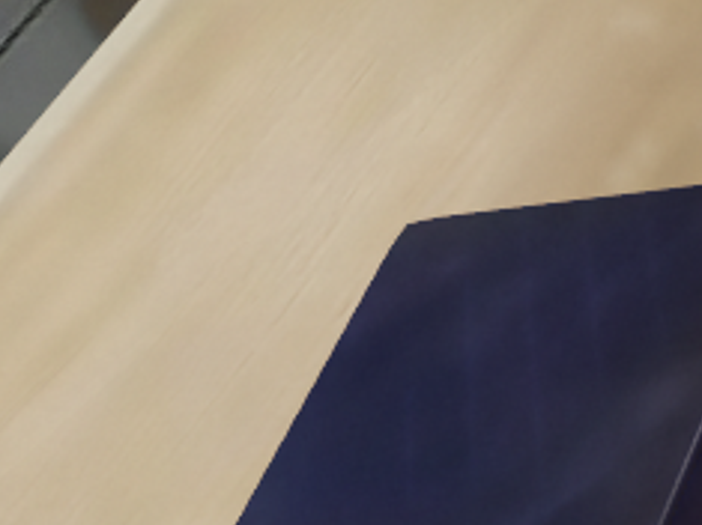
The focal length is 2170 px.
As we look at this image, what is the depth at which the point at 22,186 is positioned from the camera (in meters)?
0.587

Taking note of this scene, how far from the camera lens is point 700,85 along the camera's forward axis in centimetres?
44.5

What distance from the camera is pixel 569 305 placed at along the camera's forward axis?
8.18 inches

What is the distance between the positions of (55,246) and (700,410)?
37.8 centimetres

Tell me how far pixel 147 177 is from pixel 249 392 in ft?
0.372

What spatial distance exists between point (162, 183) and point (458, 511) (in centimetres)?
35.5

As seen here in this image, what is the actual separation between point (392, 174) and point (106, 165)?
11.1cm

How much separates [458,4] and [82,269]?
0.367ft

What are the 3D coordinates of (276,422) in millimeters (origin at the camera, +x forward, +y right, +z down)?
(438, -15, 32)

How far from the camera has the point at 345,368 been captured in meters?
0.220

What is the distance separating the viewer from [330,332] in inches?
17.79

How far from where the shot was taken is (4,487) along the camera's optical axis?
0.477 m

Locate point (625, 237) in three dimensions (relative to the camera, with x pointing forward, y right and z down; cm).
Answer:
(21.1, 2.6, -0.2)

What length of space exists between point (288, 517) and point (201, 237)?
0.307 meters

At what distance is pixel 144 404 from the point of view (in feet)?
1.545

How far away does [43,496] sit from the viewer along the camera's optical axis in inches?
18.33

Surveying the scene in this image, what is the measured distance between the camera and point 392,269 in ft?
0.751

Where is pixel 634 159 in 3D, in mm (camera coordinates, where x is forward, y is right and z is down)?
(438, 56, -20)
